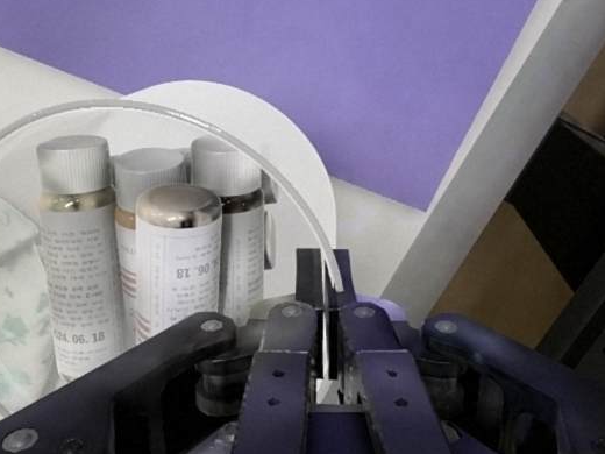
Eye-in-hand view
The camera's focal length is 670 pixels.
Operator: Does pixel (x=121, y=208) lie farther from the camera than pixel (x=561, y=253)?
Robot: no
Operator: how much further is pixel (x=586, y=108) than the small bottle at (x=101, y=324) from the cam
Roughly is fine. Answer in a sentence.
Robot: The gap is 83 centimeters.
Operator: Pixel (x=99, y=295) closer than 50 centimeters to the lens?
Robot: yes
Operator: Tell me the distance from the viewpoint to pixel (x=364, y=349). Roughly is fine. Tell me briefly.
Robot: Maybe 14 centimeters.
